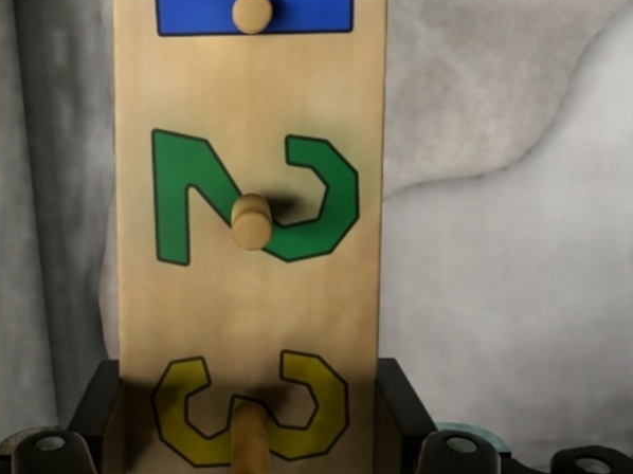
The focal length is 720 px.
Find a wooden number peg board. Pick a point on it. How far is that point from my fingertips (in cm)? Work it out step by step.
Where the fingertips would meet: pixel (246, 397), depth ≈ 16.4 cm
Wooden number peg board: pixel (247, 55), depth ≈ 14.0 cm
Ahead = object depth − fingertip depth = 14.0 − 16.4 = -2.4 cm
Right of the fingertips ≈ 0.0 cm
Down from the fingertips ≈ -7.5 cm
Distance = √(ahead² + right² + down²) = √((-2.4)² + 0.0² + (-7.5)²) = 7.9 cm
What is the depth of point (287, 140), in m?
0.14
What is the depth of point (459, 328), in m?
0.34
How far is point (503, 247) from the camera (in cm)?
34.3
